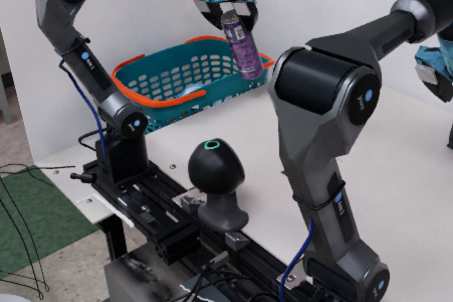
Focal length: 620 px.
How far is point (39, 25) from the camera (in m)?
1.027
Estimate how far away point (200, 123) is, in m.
1.393
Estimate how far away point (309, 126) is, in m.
0.602
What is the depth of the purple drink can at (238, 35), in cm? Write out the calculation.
True span ~ 16.1 cm
Edges: (229, 10), (255, 78)
Span in the image = sqrt((255 - 229)**2 + (78 - 10)**2) = 73 px
Depth = focal length * true span / span in the image = 620 * 16.1 / 73 = 136.7 cm
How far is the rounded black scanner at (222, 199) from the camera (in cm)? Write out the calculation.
True span ~ 16.4 cm
Edges: (208, 140), (230, 232)
Span in the image = sqrt((230 - 208)**2 + (232 - 140)**2) = 95 px
Depth = focal length * true span / span in the image = 620 * 16.4 / 95 = 107.0 cm
